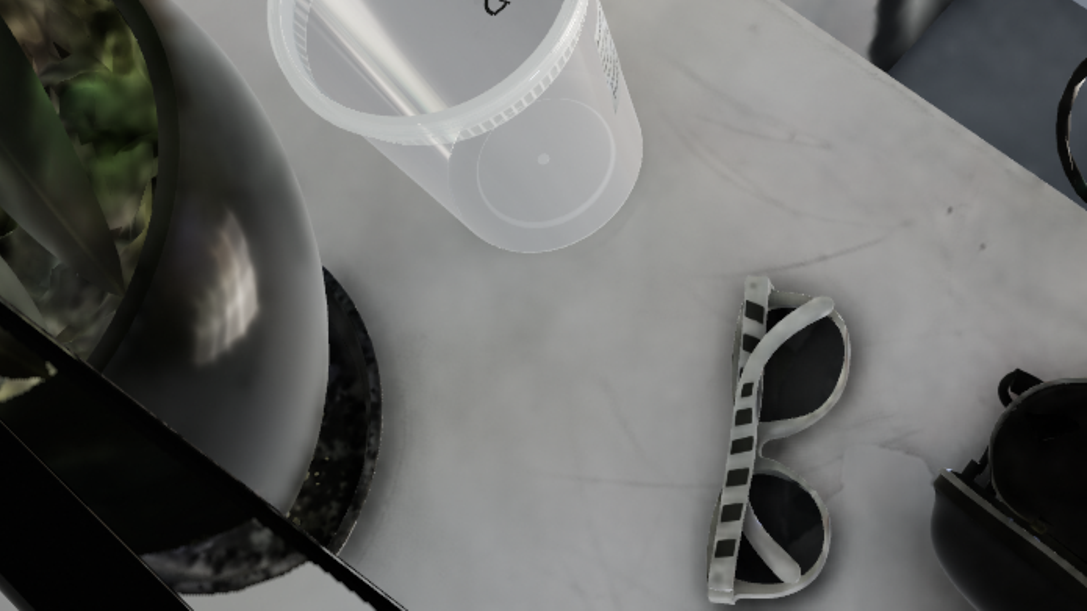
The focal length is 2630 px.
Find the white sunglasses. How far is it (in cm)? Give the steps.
Position in the image: (768, 547)
Edges: (761, 598), (801, 293)
Span in the image = √((801 − 761)² + (598 − 293)²) = 308 px
Actual span ≈ 11.4 cm
Depth = focal length × actual span / span in the image = 2630 × 11.4 / 308 = 97.3 cm
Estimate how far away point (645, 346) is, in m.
0.98
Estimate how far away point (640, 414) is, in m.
0.97
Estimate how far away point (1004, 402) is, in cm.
90.5
